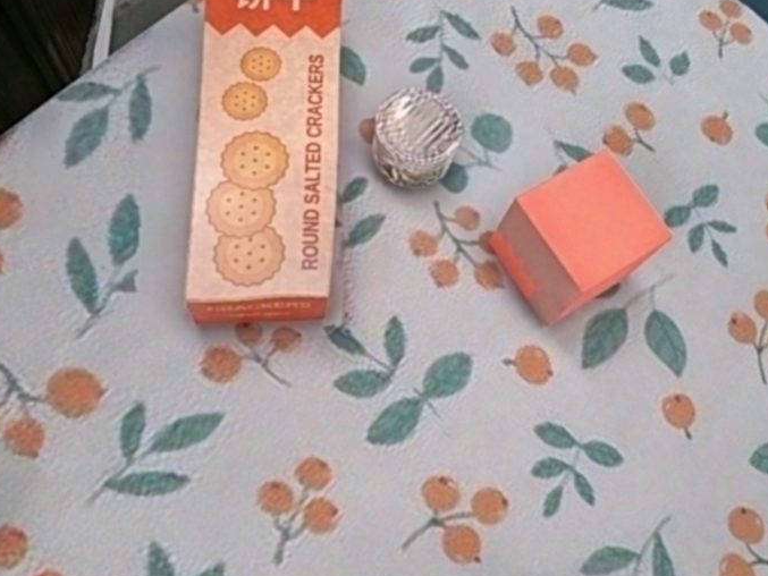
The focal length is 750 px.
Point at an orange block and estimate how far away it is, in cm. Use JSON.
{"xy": [550, 254], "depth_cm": 43.1}
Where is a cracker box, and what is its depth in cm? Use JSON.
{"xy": [287, 166], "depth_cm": 43.5}
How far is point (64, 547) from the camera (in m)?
0.393
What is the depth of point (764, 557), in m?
0.459
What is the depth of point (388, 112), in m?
0.476
